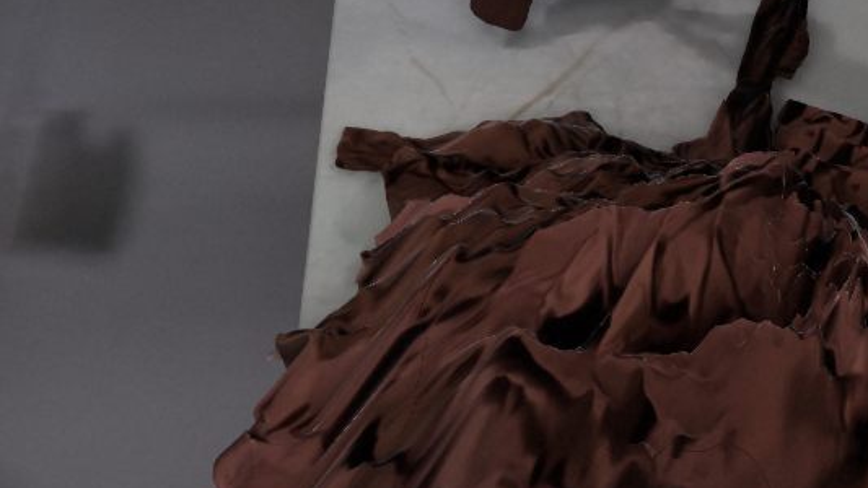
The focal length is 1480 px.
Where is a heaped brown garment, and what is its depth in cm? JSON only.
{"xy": [476, 316], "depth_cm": 110.9}
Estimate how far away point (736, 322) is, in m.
1.046
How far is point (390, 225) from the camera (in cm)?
130.6
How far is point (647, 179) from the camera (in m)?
1.196
